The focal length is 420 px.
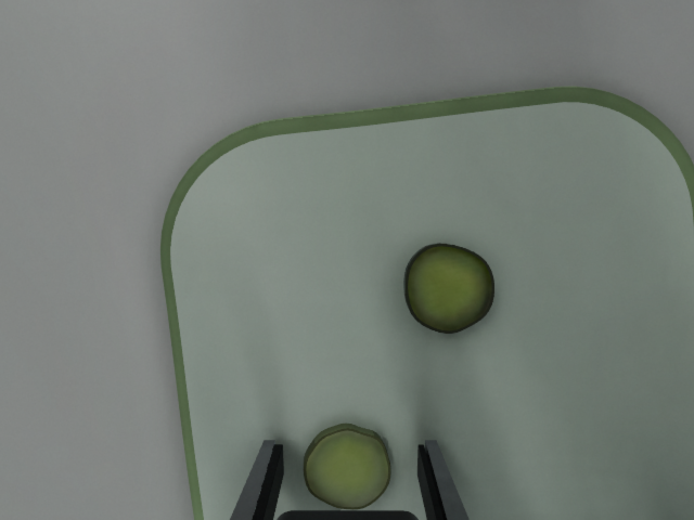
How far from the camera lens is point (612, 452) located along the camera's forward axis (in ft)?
0.51

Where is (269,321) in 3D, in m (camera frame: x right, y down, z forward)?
(-0.029, 0.023, 0.156)

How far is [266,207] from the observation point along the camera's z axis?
0.507ft

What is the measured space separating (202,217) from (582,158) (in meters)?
0.14

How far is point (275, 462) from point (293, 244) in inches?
2.96

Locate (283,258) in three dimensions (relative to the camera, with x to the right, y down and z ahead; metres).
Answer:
(-0.024, -0.001, 0.155)

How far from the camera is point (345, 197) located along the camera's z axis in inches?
6.06

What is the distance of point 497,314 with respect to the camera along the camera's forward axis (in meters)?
0.15

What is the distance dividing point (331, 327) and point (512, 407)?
75mm

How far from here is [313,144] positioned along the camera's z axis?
0.15m

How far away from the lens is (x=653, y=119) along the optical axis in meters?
0.15

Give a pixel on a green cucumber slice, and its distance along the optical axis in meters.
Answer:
(363,466), 0.152 meters

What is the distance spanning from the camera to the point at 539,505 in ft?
0.52

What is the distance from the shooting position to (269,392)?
15.7 cm

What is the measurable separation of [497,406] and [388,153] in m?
0.10
